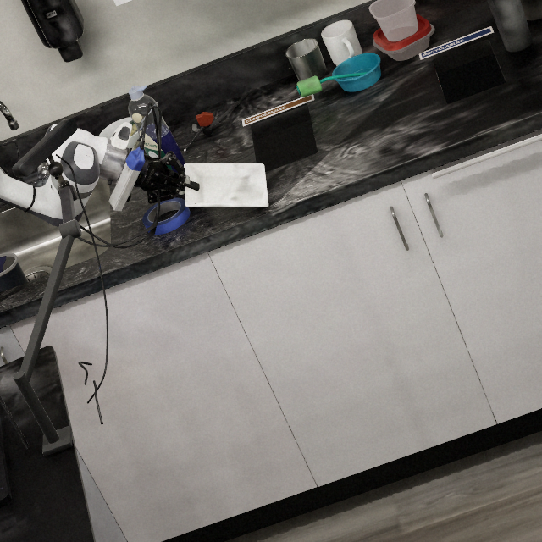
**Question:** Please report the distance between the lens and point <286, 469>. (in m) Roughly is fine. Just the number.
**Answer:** 4.7

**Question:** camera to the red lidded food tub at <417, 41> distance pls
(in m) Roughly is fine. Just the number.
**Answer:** 4.6

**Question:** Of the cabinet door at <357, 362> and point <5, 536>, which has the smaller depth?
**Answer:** point <5, 536>

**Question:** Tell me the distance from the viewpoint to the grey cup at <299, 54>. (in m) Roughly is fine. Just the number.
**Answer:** 4.8

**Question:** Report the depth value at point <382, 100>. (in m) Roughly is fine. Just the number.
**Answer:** 4.5

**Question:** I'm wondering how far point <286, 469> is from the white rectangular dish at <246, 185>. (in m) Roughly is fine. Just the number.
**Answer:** 0.7

